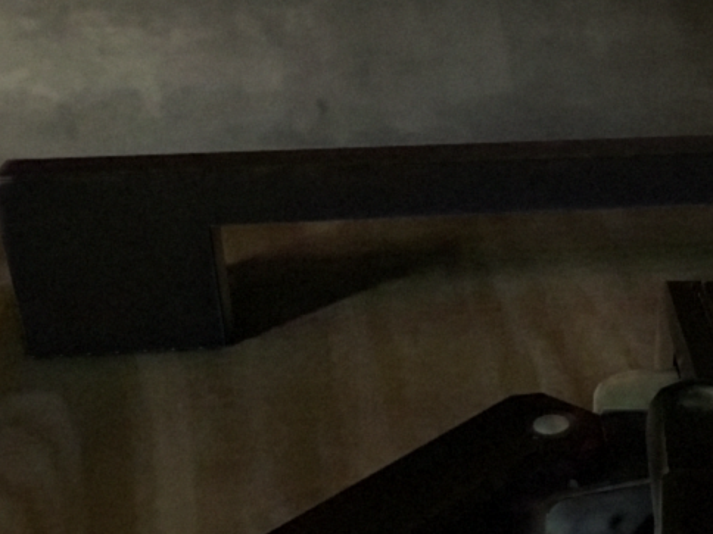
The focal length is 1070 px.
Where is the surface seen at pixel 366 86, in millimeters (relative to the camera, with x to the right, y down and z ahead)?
(10, -158, 948)

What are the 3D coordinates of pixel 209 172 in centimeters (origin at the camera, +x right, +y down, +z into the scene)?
(-2.4, -1.5, 18.1)

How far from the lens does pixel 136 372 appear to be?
0.190m

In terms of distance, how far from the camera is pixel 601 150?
181 mm

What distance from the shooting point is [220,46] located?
93.7 cm

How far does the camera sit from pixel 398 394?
17.8 centimetres

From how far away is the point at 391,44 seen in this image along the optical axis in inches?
36.62

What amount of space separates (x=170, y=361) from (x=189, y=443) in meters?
0.026

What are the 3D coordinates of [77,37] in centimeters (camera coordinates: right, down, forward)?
(-22.9, -19.1, 93.8)

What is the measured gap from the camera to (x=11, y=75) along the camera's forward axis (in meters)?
0.955

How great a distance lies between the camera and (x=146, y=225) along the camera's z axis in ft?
0.608

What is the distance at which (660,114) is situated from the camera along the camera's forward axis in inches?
37.37

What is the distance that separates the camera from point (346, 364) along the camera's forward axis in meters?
0.188
